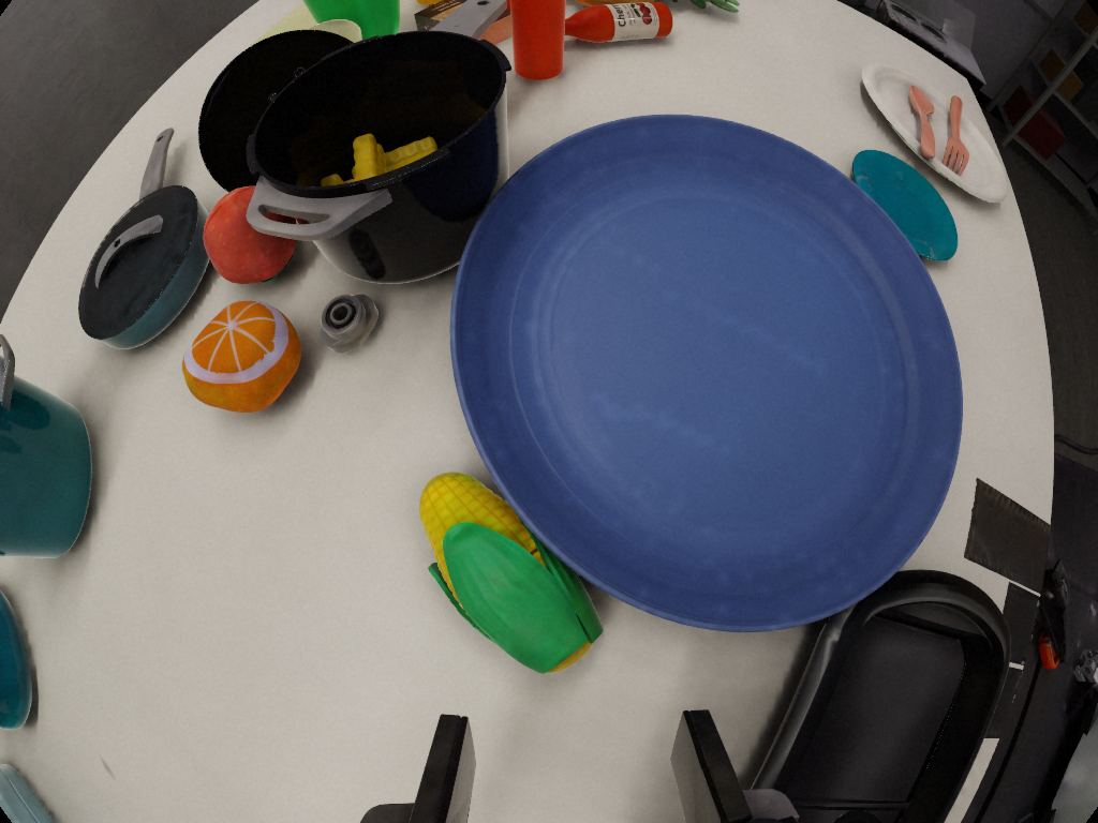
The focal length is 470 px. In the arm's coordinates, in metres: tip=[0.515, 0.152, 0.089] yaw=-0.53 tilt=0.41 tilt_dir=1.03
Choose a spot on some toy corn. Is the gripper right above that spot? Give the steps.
Toy corn: at (514, 583)
Going straight down, the gripper lands at: (562, 668)
Error right in the image ≈ -0.017 m
Error up in the image ≈ 0.041 m
Image right, in the arm's axes = (cos(yaw), sin(yaw)) = (cos(-0.53), sin(-0.53)) = (0.863, -0.506)
Image up, in the arm's axes = (-sin(yaw), cos(yaw)) = (0.506, 0.863)
Move = error right × image right + error up × image up = -0.017 × (0.863, -0.506) + 0.041 × (0.506, 0.863) = (0.006, 0.044) m
New position = tip + move = (0.515, 0.152) + (0.006, 0.044) = (0.521, 0.196) m
Length of the move = √(0.006² + 0.044²) = 0.044 m
Lined up (within 0.02 m)? 0.044 ≥ 0.02, so no
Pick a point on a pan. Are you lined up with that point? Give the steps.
Pan: at (166, 308)
Going straight down, the gripper lands at: (562, 668)
Error right in the image ≈ -0.225 m
Error up in the image ≈ 0.166 m
Image right, in the arm's axes = (cos(yaw), sin(yaw)) = (cos(-0.53), sin(-0.53)) = (0.863, -0.506)
Image up, in the arm's axes = (-sin(yaw), cos(yaw)) = (0.506, 0.863)
Move = error right × image right + error up × image up = -0.225 × (0.863, -0.506) + 0.166 × (0.506, 0.863) = (-0.110, 0.257) m
New position = tip + move = (0.515, 0.152) + (-0.110, 0.257) = (0.405, 0.409) m
Length of the move = √((-0.110)² + 0.257²) = 0.280 m
Lined up (within 0.02 m)? 0.280 ≥ 0.02, so no
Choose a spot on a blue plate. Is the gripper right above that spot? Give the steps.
Blue plate: at (710, 419)
Going straight down, the gripper lands at: (562, 668)
Error right in the image ≈ 0.064 m
Error up in the image ≈ 0.105 m
Image right, in the arm's axes = (cos(yaw), sin(yaw)) = (cos(-0.53), sin(-0.53)) = (0.863, -0.506)
Image up, in the arm's axes = (-sin(yaw), cos(yaw)) = (0.506, 0.863)
Move = error right × image right + error up × image up = 0.064 × (0.863, -0.506) + 0.105 × (0.506, 0.863) = (0.108, 0.058) m
New position = tip + move = (0.515, 0.152) + (0.108, 0.058) = (0.623, 0.210) m
Length of the move = √(0.108² + 0.058²) = 0.123 m
Lined up (within 0.02 m)? 0.123 ≥ 0.02, so no
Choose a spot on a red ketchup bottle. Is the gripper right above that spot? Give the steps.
Red ketchup bottle: at (530, 58)
Going straight down, the gripper lands at: (562, 668)
Error right in the image ≈ -0.019 m
Error up in the image ≈ 0.347 m
Image right, in the arm's axes = (cos(yaw), sin(yaw)) = (cos(-0.53), sin(-0.53)) = (0.863, -0.506)
Image up, in the arm's axes = (-sin(yaw), cos(yaw)) = (0.506, 0.863)
Move = error right × image right + error up × image up = -0.019 × (0.863, -0.506) + 0.347 × (0.506, 0.863) = (0.159, 0.309) m
New position = tip + move = (0.515, 0.152) + (0.159, 0.309) = (0.674, 0.461) m
Length of the move = √(0.159² + 0.309²) = 0.348 m
Lined up (within 0.02 m)? 0.348 ≥ 0.02, so no
